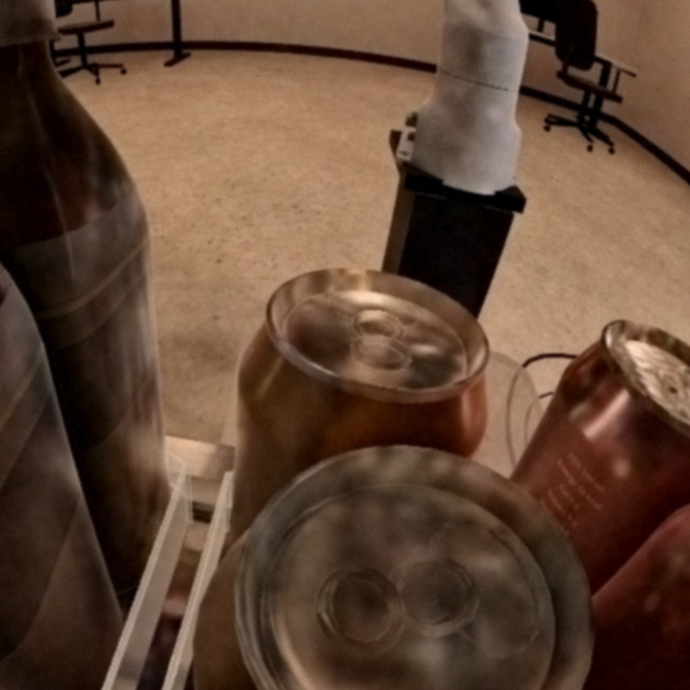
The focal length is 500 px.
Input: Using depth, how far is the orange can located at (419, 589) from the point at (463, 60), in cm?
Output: 62.4
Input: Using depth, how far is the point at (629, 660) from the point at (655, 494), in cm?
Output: 4.3
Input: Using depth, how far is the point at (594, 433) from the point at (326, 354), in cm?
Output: 7.6
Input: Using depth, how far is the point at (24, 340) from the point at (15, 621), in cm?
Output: 5.2
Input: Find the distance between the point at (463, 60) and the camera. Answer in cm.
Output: 54.0
